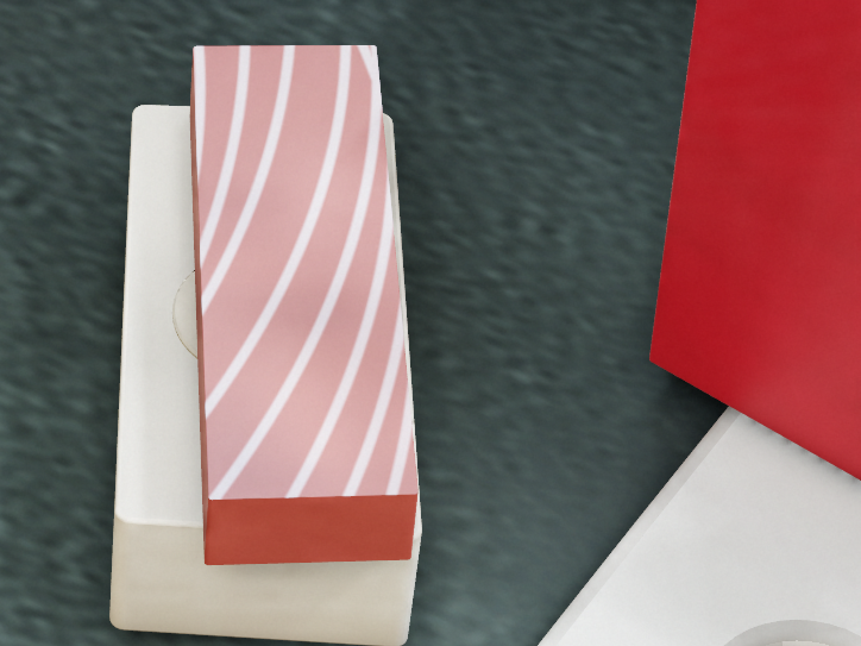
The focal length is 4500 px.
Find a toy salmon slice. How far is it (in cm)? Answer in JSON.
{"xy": [339, 462], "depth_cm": 53.5}
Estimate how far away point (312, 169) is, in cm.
56.5
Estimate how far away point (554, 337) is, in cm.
59.5
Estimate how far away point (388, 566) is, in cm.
54.8
